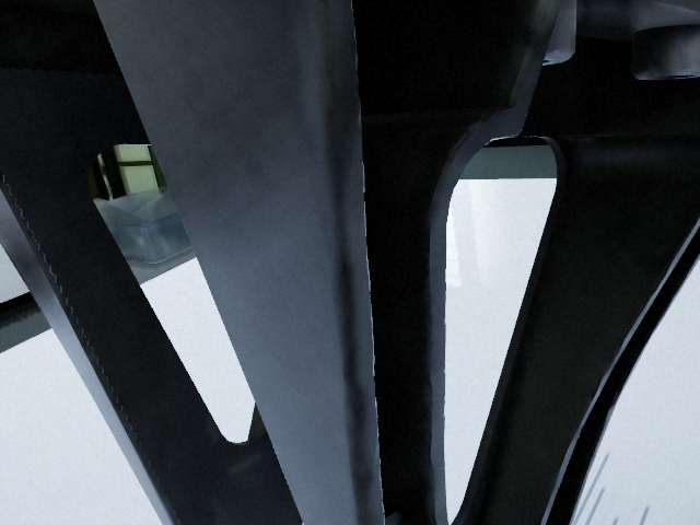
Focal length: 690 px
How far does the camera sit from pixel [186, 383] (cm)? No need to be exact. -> about 8 cm
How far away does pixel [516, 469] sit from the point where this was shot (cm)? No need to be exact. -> about 7 cm
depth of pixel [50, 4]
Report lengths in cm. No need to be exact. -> about 7 cm
